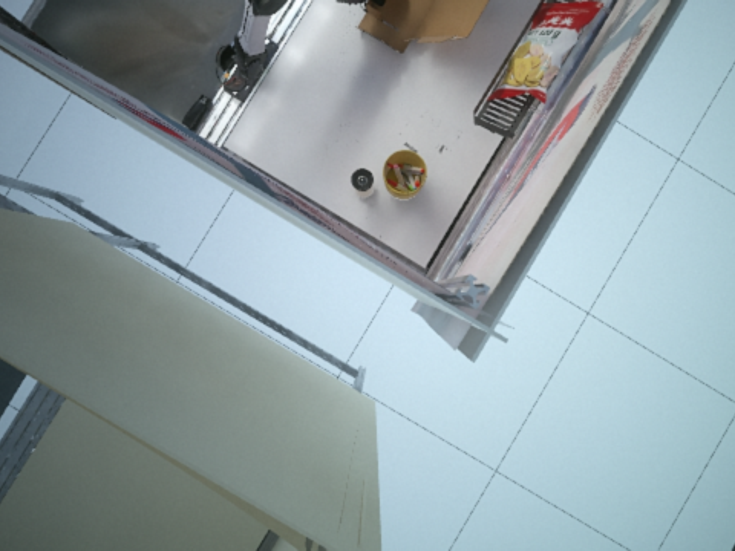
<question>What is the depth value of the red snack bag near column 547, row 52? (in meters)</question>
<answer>1.25</answer>
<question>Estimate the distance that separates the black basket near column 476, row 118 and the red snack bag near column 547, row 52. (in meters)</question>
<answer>0.21</answer>
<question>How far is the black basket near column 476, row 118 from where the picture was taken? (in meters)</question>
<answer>1.31</answer>
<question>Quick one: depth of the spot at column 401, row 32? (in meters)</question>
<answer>1.69</answer>
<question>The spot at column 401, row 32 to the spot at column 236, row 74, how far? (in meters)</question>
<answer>0.50</answer>
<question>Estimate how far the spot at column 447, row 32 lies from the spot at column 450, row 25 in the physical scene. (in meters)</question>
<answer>0.03</answer>
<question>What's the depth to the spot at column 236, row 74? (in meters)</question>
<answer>1.69</answer>
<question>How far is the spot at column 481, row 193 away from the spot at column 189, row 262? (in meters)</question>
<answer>1.37</answer>
